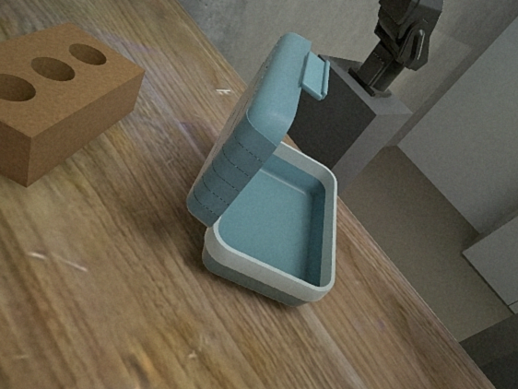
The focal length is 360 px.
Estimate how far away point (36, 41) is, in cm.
19.6
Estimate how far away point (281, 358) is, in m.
0.192
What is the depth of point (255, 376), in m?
0.178
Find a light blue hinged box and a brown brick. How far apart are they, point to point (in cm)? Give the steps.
Light blue hinged box: pixel (289, 191), depth: about 28.5 cm
Brown brick: pixel (102, 86), depth: about 20.1 cm
Gap in the image plane: about 11.8 cm
Depth gap = 28.5 - 20.1 = 8.4 cm
Distance = sqrt(gap in the image plane^2 + depth gap^2) = sqrt(11.8^2 + 8.4^2) = 14.5 cm
